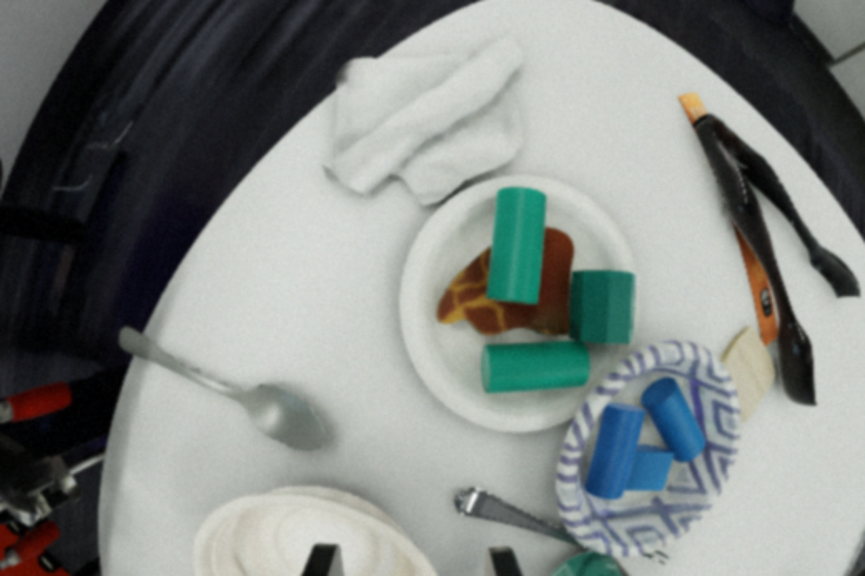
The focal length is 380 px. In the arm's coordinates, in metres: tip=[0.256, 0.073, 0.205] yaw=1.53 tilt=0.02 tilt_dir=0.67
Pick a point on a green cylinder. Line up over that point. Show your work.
Green cylinder: at (521, 235)
Spot straight below the gripper: (410, 416)
Gap right in the picture ~ 0.056 m
Gap up in the picture ~ 0.104 m
Picture right, in the arm's axes = (cos(yaw), sin(yaw)) = (cos(1.53), sin(1.53)) = (0.041, 0.999)
Picture up, in the arm's axes = (-sin(yaw), cos(yaw)) = (-0.999, 0.041)
Move = gap right * picture right + gap up * picture up = 0.056 * (0.041, 0.999) + 0.104 * (-0.999, 0.041) = (-0.102, 0.060) m
New position = tip + move = (0.256, 0.073) + (-0.102, 0.060) = (0.154, 0.133) m
Distance to move = sqrt((-0.102)**2 + 0.060**2) = 0.118 m
Lined up before the move (within 0.02 m)? 0.118 >= 0.02, so no
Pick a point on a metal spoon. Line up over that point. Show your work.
Metal spoon: at (273, 407)
Spot straight below the gripper: (410, 416)
Gap right in the picture ~ -0.088 m
Gap up in the picture ~ 0.004 m
Picture right, in the arm's axes = (cos(yaw), sin(yaw)) = (cos(1.53), sin(1.53)) = (0.041, 0.999)
Picture up, in the arm's axes = (-sin(yaw), cos(yaw)) = (-0.999, 0.041)
Move = gap right * picture right + gap up * picture up = -0.088 * (0.041, 0.999) + 0.004 * (-0.999, 0.041) = (-0.008, -0.088) m
New position = tip + move = (0.256, 0.073) + (-0.008, -0.088) = (0.248, -0.015) m
Distance to move = sqrt((-0.008)**2 + (-0.088)**2) = 0.088 m
Lined up before the move (within 0.02 m)? 0.088 >= 0.02, so no
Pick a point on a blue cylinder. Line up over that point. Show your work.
Blue cylinder: at (667, 407)
Spot straight below the gripper: (410, 416)
Gap right in the picture ~ 0.163 m
Gap up in the picture ~ 0.003 m
Picture right, in the arm's axes = (cos(yaw), sin(yaw)) = (cos(1.53), sin(1.53)) = (0.041, 0.999)
Picture up, in the arm's axes = (-sin(yaw), cos(yaw)) = (-0.999, 0.041)
Move = gap right * picture right + gap up * picture up = 0.163 * (0.041, 0.999) + 0.003 * (-0.999, 0.041) = (0.004, 0.163) m
New position = tip + move = (0.256, 0.073) + (0.004, 0.163) = (0.260, 0.236) m
Distance to move = sqrt(0.004**2 + 0.163**2) = 0.163 m
Lined up before the move (within 0.02 m)? 0.163 >= 0.02, so no
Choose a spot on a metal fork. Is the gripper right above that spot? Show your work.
Metal fork: at (471, 501)
Spot straight below the gripper: (410, 416)
Gap right in the picture ~ 0.040 m
Gap up in the picture ~ -0.061 m
Picture right, in the arm's axes = (cos(yaw), sin(yaw)) = (cos(1.53), sin(1.53)) = (0.041, 0.999)
Picture up, in the arm's axes = (-sin(yaw), cos(yaw)) = (-0.999, 0.041)
Move = gap right * picture right + gap up * picture up = 0.040 * (0.041, 0.999) + (-0.061) * (-0.999, 0.041) = (0.063, 0.037) m
New position = tip + move = (0.256, 0.073) + (0.063, 0.037) = (0.319, 0.110) m
Distance to move = sqrt(0.063**2 + 0.037**2) = 0.073 m
Lined up (within 0.02 m)? 0.073 >= 0.02, so no
